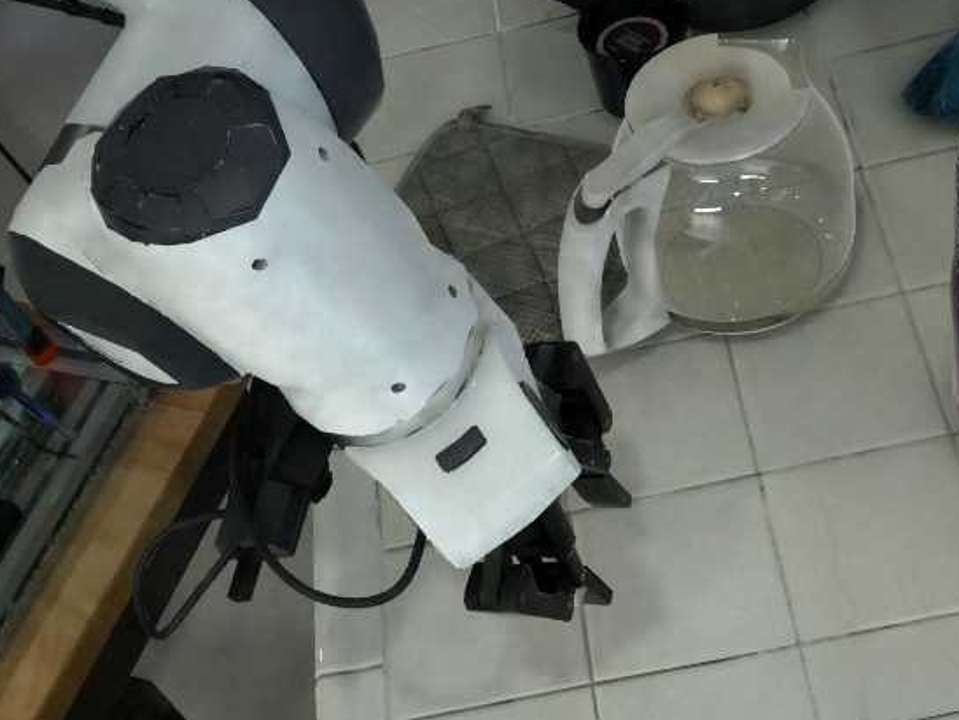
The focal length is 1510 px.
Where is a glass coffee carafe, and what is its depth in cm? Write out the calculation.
Pixel: (721, 256)
Opposite edges: (679, 43), (720, 334)
Span in the image = √((720 - 679)² + (334 - 43)²) = 294 px
Physical span ≈ 17.0 cm
Depth = focal length × physical span / span in the image = 1510 × 17.0 / 294 = 87.3 cm
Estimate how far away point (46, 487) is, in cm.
113.2
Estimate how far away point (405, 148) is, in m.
1.08
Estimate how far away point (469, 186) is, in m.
1.03
